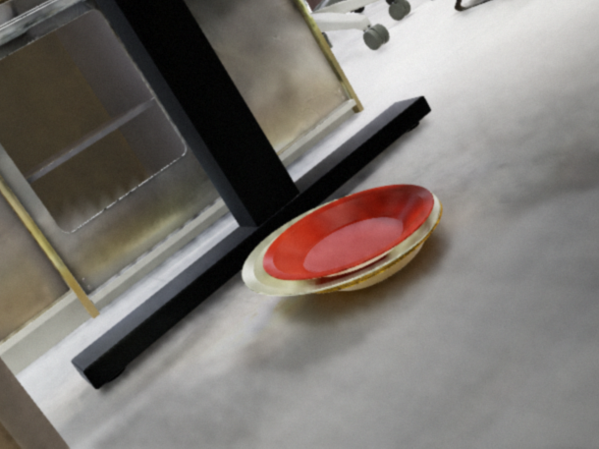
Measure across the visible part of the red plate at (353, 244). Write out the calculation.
Physical size ≈ 17.8 cm
Opposite edges: (264, 270), (433, 197)
Size in the image = √((433 - 264)² + (270 - 197)²) = 184 px
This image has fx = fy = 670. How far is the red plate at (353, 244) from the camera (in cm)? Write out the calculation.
Distance = focal length · physical size / size in the image = 670 · 17.8 / 184 = 64.8 cm
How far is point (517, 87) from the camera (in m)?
0.91
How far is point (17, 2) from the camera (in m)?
1.00
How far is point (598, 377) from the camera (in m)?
0.38
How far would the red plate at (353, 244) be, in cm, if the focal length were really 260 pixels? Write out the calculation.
Distance = focal length · physical size / size in the image = 260 · 17.8 / 184 = 25.2 cm
